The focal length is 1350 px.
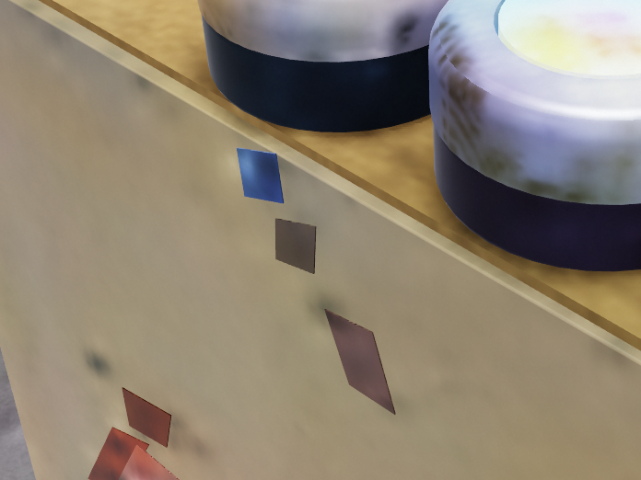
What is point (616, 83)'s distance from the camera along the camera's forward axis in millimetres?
255

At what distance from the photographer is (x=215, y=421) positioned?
416 mm

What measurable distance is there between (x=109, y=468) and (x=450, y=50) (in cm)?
28.8

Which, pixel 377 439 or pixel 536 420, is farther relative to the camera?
pixel 377 439

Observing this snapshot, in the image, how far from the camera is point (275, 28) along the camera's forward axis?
0.302 meters

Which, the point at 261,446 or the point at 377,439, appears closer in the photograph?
the point at 377,439

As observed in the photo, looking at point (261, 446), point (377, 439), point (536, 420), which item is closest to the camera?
point (536, 420)

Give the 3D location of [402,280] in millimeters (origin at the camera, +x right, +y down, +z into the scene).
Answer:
(18, 9, 302)

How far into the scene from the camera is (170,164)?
14.16 inches

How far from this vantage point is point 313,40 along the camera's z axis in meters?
0.300

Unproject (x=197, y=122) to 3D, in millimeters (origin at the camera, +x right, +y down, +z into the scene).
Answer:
(-31, -29, 338)

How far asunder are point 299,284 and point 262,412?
6.4 centimetres

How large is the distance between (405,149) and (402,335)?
43mm

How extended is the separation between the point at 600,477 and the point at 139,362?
7.78 inches

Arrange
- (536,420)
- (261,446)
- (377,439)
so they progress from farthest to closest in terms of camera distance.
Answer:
(261,446) > (377,439) > (536,420)

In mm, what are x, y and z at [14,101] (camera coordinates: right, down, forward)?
(-94, -43, 418)

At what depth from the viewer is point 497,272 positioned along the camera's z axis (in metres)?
0.277

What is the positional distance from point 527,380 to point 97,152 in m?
0.161

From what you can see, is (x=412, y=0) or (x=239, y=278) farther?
(x=239, y=278)

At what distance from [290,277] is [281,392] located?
4.7cm

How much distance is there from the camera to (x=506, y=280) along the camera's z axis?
27.5cm

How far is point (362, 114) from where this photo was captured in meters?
0.313

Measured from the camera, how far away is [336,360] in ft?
1.121
